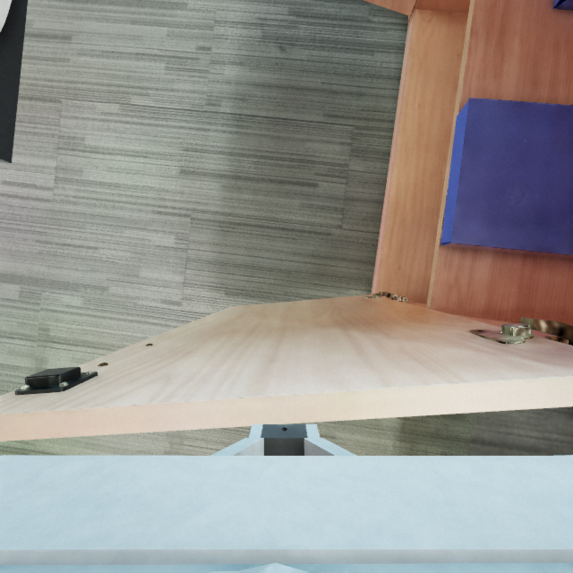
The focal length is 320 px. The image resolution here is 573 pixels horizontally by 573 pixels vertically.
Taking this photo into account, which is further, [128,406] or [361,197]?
[361,197]

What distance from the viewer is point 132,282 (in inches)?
43.17

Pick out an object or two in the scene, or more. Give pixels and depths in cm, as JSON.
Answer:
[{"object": "cabinet door", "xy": [313, 352], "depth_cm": 30.1}]

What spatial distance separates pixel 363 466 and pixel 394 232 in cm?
95.2

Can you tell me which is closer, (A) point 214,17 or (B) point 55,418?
(B) point 55,418

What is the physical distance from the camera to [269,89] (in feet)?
3.453

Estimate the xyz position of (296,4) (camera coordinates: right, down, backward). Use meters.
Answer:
(0.033, -0.909, -1.041)

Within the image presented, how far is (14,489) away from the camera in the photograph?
7.9 centimetres

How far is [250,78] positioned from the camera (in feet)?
3.463

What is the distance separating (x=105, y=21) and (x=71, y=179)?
0.540 metres

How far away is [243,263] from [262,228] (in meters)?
0.131

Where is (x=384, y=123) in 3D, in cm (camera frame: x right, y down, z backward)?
(31.4, -52.3, -103.3)

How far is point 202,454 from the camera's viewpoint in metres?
1.096

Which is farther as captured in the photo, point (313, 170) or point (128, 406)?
point (313, 170)

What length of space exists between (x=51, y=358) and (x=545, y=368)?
4.453 ft

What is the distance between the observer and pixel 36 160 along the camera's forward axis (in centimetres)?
110.7

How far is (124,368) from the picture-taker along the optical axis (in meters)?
0.304

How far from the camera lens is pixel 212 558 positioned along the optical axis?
2.39 inches
